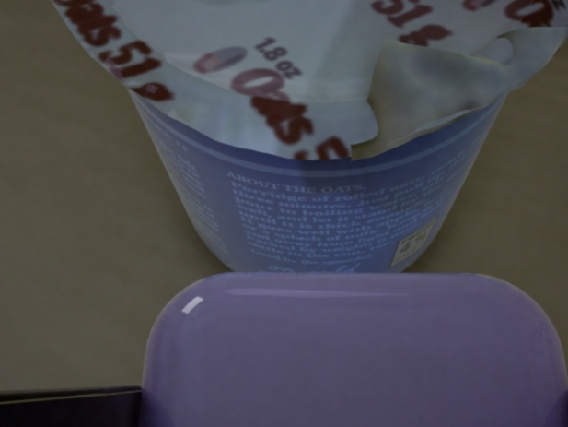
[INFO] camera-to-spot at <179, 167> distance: 155 mm
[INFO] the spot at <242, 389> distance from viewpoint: 74 mm
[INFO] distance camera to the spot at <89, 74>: 230 mm
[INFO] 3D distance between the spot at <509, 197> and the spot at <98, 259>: 108 mm
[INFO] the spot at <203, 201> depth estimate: 163 mm
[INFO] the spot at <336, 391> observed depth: 74 mm
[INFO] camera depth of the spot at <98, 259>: 200 mm
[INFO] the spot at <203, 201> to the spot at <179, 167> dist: 11 mm
